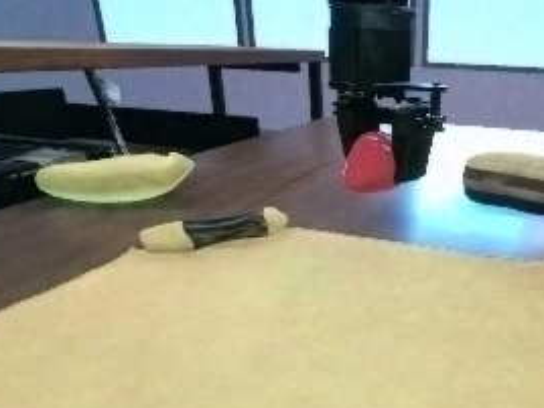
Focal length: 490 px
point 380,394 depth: 6.5 in
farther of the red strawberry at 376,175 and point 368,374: The red strawberry at 376,175
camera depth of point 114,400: 7.3 in
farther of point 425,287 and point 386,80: Point 386,80
